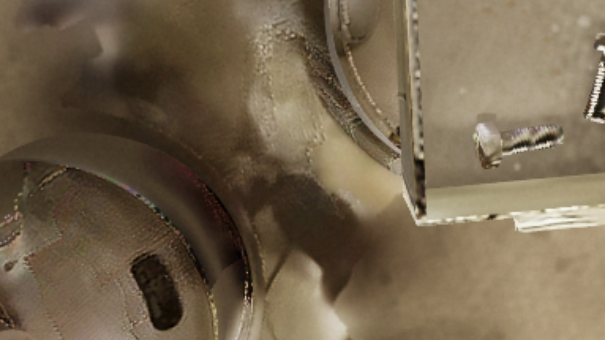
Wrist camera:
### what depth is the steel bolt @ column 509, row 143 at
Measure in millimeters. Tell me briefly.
Roughly 267 mm.

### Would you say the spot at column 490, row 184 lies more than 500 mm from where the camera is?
No

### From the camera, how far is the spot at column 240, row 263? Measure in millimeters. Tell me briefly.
About 1228 mm from the camera.

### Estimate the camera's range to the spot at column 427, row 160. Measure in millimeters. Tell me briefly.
Approximately 284 mm.

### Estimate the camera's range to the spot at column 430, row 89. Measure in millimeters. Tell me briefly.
Somewhere near 280 mm.

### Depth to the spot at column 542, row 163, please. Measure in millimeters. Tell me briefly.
Roughly 280 mm.

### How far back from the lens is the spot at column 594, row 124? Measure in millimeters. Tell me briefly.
Around 277 mm.

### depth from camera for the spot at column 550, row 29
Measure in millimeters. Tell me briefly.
About 274 mm.

